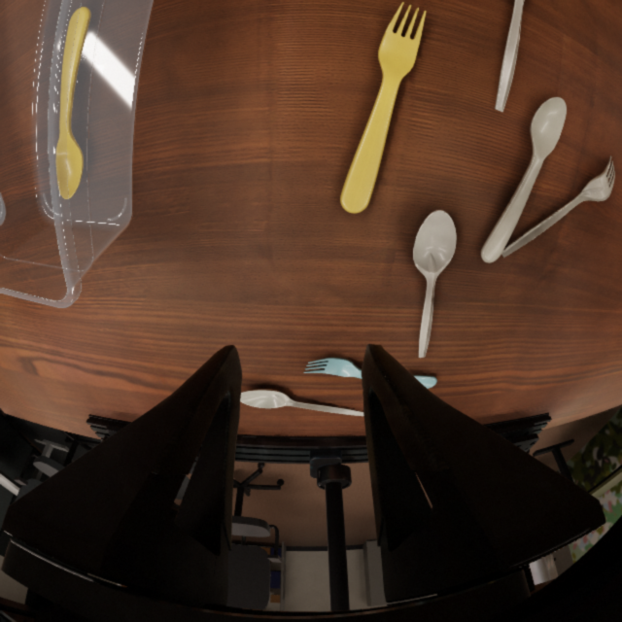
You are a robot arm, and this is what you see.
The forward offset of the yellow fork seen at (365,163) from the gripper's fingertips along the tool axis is 0.140 m.
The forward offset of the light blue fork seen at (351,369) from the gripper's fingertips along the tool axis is 0.148 m.
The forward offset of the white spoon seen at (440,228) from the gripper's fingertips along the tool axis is 0.141 m.
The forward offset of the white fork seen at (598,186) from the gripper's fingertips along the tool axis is 0.130 m.
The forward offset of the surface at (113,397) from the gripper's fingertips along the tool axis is 0.163 m.
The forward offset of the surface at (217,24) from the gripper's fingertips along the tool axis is 0.148 m.
